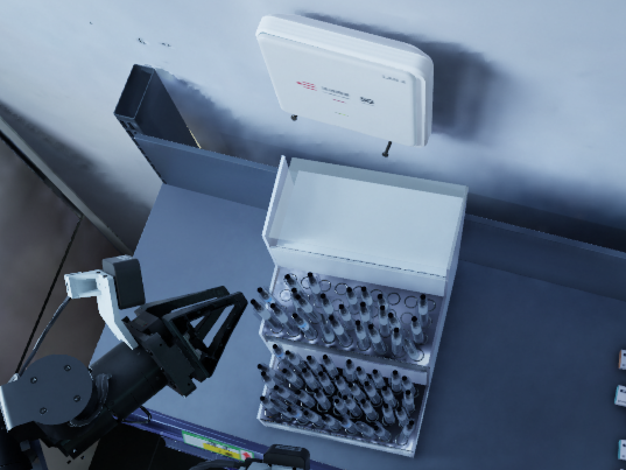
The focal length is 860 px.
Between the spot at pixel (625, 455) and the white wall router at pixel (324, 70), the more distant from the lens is the spot at pixel (625, 455).
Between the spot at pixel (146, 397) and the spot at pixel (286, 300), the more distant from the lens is the spot at pixel (286, 300).
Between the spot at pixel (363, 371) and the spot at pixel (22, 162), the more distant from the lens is the spot at pixel (22, 162).
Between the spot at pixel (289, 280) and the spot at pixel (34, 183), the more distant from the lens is the spot at pixel (34, 183).
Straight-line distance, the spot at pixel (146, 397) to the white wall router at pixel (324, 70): 35cm.
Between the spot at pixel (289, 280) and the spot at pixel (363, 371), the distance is 14cm.
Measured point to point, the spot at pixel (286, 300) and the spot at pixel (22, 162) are 83cm apart.
